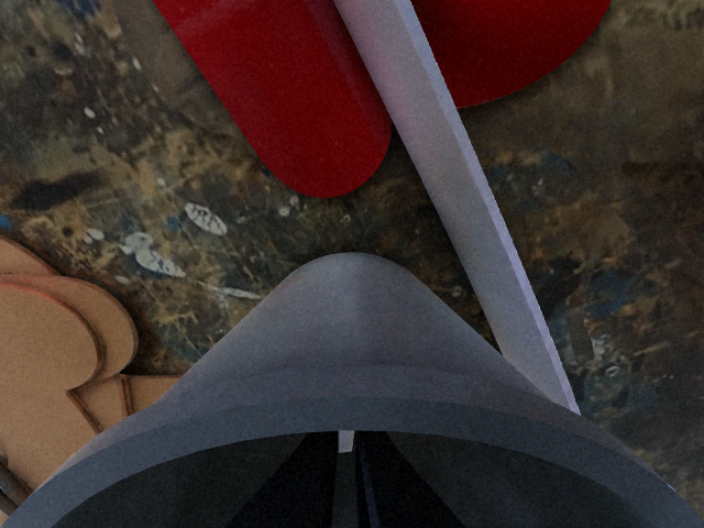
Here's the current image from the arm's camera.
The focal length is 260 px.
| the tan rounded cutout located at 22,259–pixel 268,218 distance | 12.4cm. |
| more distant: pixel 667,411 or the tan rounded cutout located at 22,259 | Pixel 667,411. |
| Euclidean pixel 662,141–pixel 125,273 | 27.3cm. |
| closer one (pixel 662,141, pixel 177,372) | Pixel 662,141. |
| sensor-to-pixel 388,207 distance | 13.0cm. |
